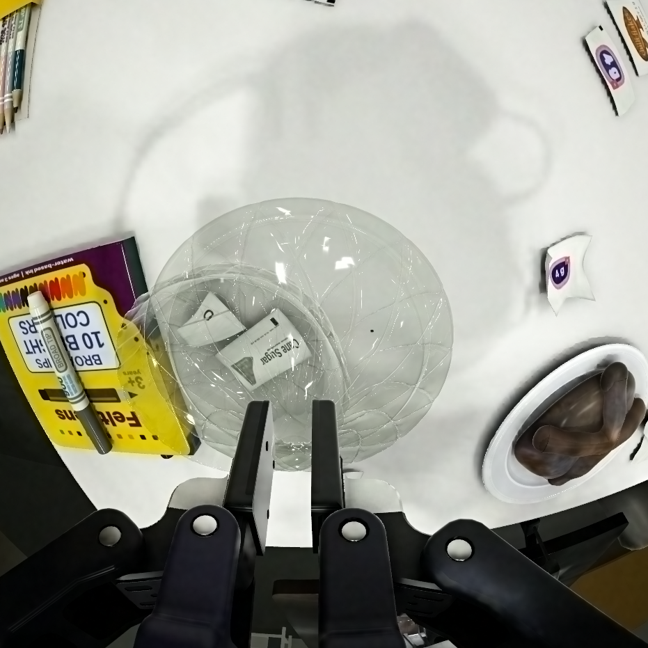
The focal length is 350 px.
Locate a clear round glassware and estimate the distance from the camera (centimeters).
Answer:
(271, 313), 10.5 centimeters

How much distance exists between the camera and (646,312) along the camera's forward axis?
202 mm

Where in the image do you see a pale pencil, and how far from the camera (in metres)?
(8, 99), 0.130 metres

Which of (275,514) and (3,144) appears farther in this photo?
(275,514)

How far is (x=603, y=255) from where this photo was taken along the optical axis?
0.185 metres

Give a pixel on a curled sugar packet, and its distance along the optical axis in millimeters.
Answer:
(562,259), 187 millimeters

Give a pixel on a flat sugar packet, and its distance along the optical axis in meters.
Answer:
(624, 101), 0.133 meters

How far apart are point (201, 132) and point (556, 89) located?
0.684ft

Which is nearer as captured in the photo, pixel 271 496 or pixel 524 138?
pixel 524 138

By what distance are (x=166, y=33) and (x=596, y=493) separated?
1.965 feet

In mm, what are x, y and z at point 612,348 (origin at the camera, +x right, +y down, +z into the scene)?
(222, 17, 203)

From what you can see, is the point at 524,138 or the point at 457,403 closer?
the point at 524,138

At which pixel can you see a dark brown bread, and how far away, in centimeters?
(580,423), 21.3 centimeters

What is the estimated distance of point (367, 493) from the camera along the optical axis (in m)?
0.067

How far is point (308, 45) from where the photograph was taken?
14.1 cm

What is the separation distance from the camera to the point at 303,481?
27.6 centimetres

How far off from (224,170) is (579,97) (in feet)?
0.724

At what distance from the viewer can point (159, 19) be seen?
0.420 feet

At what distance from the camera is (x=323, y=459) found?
0.073 m

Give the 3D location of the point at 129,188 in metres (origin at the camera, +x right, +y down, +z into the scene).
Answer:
(-0.114, -0.081, 0.173)

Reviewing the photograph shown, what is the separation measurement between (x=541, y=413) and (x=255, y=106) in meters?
0.298

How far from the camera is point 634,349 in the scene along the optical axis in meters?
0.204
